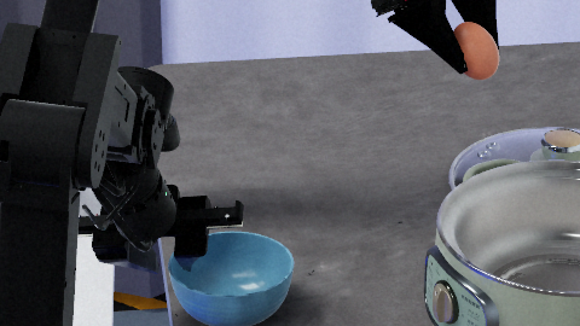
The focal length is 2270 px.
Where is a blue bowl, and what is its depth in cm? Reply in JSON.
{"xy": [215, 281], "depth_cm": 218.1}
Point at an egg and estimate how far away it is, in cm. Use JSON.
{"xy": [481, 54], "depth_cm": 211.0}
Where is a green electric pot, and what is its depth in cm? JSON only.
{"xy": [555, 266], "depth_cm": 214.1}
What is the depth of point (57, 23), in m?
2.180
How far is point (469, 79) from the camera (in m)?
2.592
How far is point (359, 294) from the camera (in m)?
2.188
